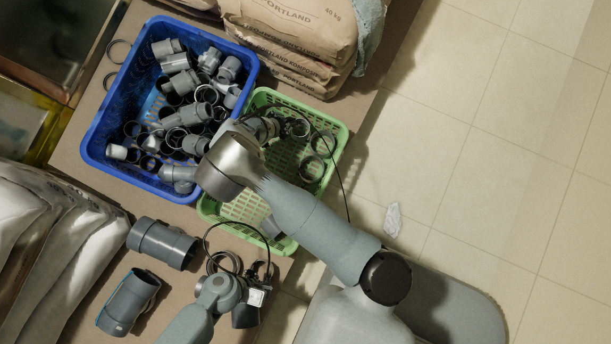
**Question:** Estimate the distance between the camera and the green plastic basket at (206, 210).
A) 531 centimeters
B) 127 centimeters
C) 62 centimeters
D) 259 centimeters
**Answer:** B)

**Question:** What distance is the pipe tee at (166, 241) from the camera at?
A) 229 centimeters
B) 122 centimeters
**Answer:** B)

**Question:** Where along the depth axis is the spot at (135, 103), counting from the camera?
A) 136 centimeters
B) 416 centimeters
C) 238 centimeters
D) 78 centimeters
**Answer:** A)

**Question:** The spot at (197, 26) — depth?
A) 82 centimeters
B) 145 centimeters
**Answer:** B)

